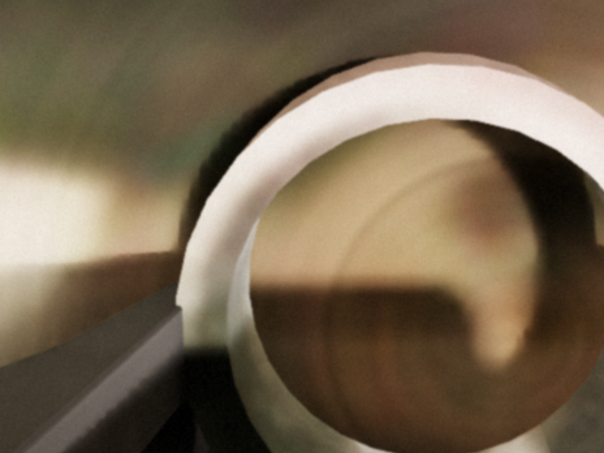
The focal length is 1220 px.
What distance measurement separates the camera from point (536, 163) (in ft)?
0.517

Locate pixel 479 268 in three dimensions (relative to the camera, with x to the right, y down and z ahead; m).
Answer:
(0.024, 0.006, 0.161)

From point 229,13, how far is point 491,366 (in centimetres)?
5.8

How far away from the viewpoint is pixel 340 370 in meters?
0.165

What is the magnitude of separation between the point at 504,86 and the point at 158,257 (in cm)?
6.3

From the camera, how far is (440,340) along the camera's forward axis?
164mm

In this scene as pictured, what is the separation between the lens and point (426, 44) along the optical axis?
154 mm

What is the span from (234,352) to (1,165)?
0.047 m

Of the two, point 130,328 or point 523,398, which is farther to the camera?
point 523,398

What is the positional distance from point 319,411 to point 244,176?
0.191 feet

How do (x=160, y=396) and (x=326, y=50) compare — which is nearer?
(x=160, y=396)

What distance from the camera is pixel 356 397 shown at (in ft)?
0.544

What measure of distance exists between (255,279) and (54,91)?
3.5 centimetres

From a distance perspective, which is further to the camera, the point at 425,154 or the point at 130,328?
the point at 425,154

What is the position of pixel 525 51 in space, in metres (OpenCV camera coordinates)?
(0.028, -0.022, 0.153)

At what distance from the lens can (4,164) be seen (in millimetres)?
154

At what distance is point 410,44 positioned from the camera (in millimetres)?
154

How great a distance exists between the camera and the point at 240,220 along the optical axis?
117mm

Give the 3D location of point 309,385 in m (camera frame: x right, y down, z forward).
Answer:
(0.001, 0.022, 0.165)

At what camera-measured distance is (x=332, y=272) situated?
0.163 meters
